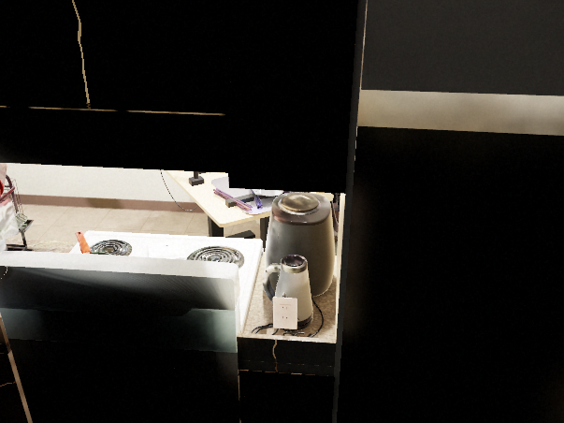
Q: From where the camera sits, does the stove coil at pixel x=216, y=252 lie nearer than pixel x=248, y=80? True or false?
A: false
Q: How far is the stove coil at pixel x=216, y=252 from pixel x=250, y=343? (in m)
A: approximately 0.59 meters
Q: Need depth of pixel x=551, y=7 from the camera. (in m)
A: approximately 1.17 meters
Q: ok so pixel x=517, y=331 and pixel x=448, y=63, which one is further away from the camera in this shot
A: pixel x=517, y=331
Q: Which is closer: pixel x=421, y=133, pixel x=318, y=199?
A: pixel x=421, y=133
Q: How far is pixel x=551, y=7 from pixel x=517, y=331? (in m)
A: approximately 0.90 meters
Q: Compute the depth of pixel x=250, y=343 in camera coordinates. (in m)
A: approximately 1.69 meters
